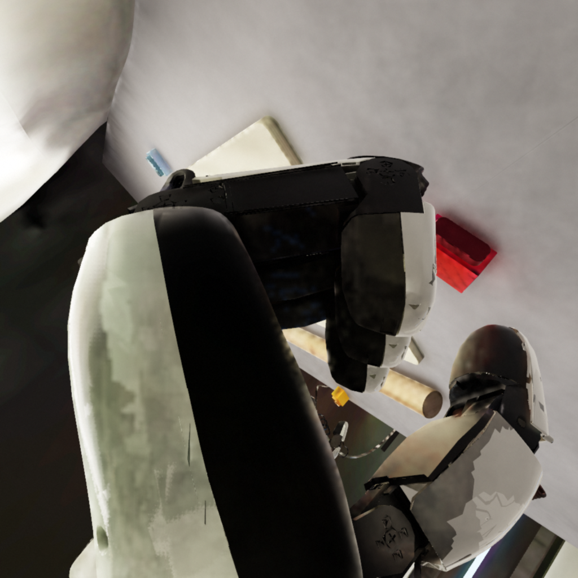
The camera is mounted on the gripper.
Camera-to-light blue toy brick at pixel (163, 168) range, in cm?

About 44.7 cm.

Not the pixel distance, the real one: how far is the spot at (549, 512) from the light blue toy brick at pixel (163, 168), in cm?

About 54.4 cm.

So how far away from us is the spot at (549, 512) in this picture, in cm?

About 35.4 cm.

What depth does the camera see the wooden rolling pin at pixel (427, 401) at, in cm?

About 32.9 cm.

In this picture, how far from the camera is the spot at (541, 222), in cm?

About 14.0 cm.

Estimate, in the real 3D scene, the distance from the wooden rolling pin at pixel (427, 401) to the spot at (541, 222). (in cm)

About 22.8 cm.

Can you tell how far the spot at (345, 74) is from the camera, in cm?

About 15.7 cm.

